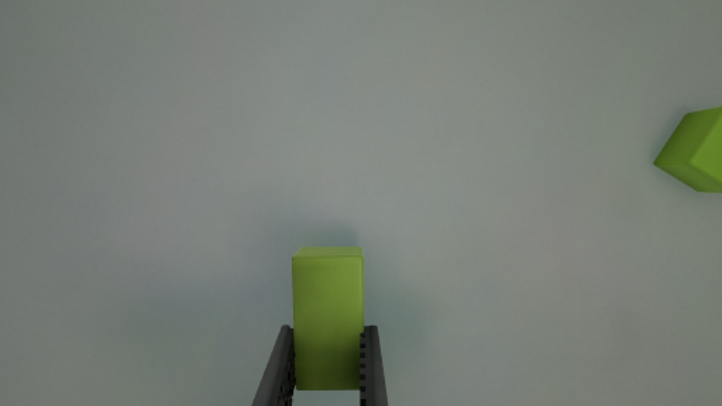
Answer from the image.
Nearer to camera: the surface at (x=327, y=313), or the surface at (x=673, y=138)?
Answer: the surface at (x=327, y=313)
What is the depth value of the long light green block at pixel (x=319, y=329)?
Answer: 4.3 inches
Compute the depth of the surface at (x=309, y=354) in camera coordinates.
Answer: 4.4 inches
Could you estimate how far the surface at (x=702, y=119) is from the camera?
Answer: 4.8 inches
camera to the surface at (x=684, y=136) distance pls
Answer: 5.0 inches
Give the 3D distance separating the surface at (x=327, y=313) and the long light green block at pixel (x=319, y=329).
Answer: 0.3 inches
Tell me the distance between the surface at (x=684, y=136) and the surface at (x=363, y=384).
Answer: 7.0 inches
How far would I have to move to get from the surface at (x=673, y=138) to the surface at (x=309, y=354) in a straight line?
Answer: 7.7 inches
